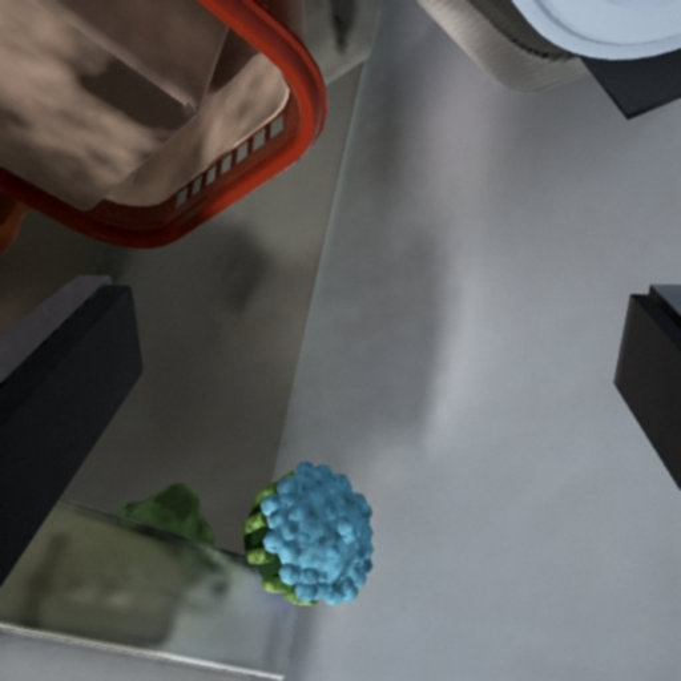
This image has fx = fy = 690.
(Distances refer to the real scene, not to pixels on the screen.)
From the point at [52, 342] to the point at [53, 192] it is 19.6 centimetres.
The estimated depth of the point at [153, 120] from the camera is 20.2 centimetres.
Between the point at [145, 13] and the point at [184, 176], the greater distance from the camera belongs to the point at [184, 176].
